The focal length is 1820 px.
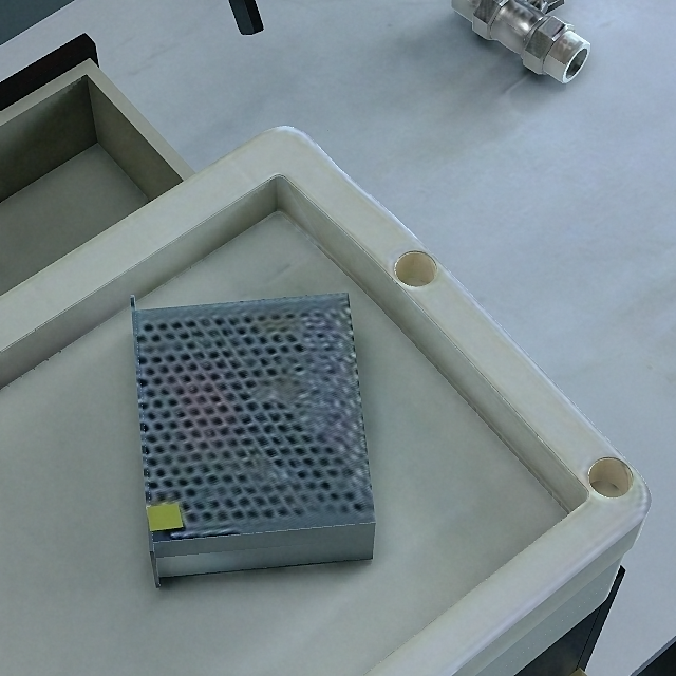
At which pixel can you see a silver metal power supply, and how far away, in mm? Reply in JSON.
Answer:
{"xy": [277, 491], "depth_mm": 735}

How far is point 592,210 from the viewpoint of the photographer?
1.198 m

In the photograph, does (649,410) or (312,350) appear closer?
(312,350)

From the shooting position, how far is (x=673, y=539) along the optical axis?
3.557 feet

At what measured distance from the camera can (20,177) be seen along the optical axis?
3.408 ft

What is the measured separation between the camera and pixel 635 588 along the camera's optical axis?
106.8 cm

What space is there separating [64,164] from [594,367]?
35.0 centimetres

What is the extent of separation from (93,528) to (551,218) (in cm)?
51.4

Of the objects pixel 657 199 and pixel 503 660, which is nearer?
pixel 503 660

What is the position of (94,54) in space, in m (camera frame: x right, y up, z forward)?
(-0.135, 0.158, 1.015)

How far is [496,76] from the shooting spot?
1250 millimetres

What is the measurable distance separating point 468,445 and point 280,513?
0.343 ft

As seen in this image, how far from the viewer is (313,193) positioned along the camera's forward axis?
2.703 feet

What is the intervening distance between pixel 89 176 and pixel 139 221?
24.8 centimetres

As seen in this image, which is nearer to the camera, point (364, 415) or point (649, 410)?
point (364, 415)

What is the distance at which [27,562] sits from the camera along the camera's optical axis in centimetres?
76.3

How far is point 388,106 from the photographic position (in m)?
1.236

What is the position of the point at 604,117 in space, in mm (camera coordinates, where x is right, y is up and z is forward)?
(181, 149, 1235)
